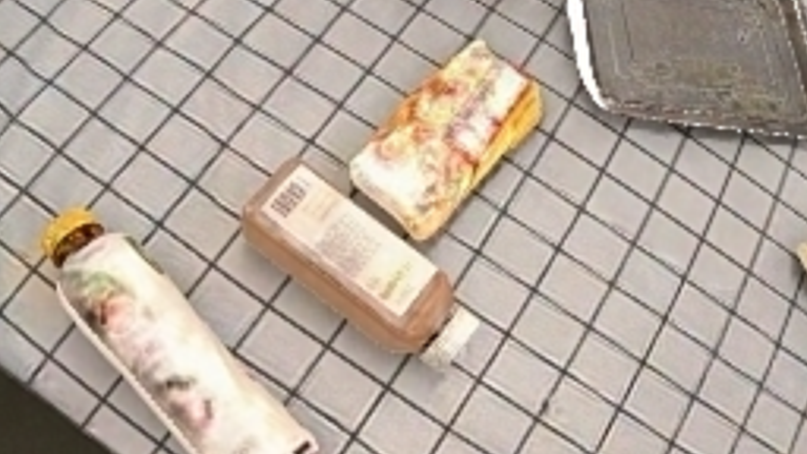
What width must the gripper clear to close on the brown drink bottle located at (351, 272)? I need it in mm. Leave out the unit.
61
What's the range from the camera to the brown drink bottle located at (351, 272)? I need it in mm. Leave out the unit.
468
Figure out whether the steel tray located at (710, 39) or the white bottle located at (219, 430) is nearer the camera.
white bottle
